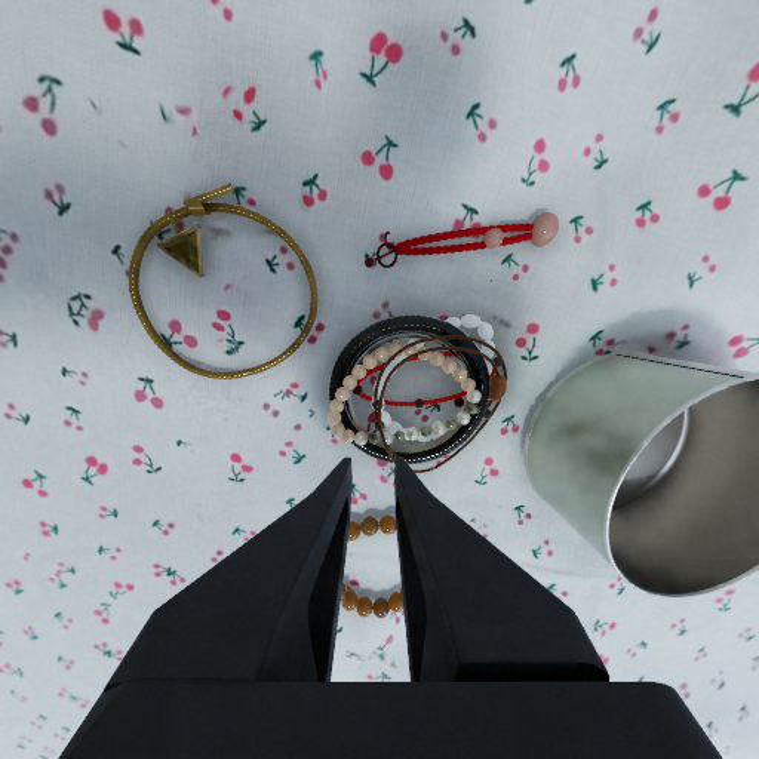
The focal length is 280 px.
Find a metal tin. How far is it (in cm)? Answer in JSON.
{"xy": [630, 458], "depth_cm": 9.8}
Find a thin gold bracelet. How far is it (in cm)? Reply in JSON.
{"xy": [197, 205], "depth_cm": 10.6}
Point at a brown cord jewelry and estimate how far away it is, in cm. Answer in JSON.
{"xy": [495, 389], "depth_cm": 14.1}
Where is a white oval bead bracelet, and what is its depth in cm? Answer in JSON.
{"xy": [482, 329], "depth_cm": 13.2}
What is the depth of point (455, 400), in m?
0.149
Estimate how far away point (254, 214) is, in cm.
11.2
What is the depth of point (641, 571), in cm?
13.0
